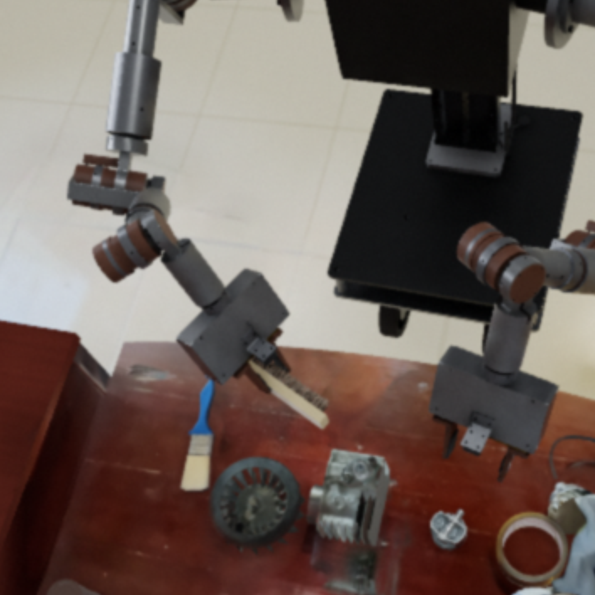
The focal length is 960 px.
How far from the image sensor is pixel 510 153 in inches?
85.24

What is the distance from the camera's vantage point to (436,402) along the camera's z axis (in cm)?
122.0

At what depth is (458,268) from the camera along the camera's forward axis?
2.074 meters

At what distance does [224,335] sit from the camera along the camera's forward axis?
52.22 inches

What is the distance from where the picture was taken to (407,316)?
2.437 m

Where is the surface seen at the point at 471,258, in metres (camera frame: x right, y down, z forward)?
(0.203, -0.046, 1.125)

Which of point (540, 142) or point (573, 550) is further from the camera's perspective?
point (540, 142)

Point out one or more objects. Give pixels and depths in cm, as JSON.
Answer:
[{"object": "dark grey cooling fan", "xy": [254, 528], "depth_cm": 136.9}, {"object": "light wooden wire brush", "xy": [286, 394], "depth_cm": 138.9}]

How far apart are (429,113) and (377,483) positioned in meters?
1.206

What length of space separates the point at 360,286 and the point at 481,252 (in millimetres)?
1088

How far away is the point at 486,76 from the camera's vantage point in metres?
1.552

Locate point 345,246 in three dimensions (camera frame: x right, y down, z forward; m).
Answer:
(0.107, -0.114, 2.152)

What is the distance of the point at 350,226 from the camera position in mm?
2174

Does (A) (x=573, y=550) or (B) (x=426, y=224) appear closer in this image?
(A) (x=573, y=550)

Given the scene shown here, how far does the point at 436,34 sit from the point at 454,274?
680 mm

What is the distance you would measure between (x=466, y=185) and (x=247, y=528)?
42.57 inches

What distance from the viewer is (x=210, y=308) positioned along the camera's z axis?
4.314ft

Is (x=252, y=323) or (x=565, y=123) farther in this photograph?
(x=565, y=123)
